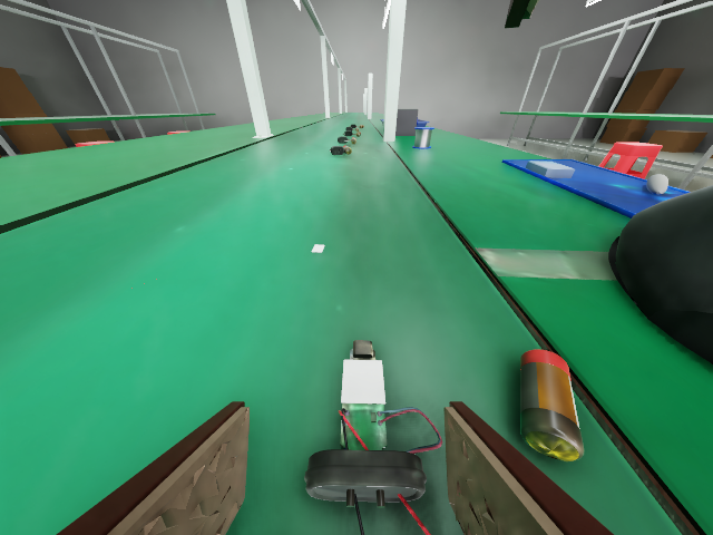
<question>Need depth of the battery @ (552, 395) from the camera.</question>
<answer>Its depth is about 3.1 inches.</answer>
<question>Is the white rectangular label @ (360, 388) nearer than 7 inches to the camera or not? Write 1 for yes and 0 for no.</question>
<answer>1</answer>
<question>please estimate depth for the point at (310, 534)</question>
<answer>It's 2.5 inches away.</answer>
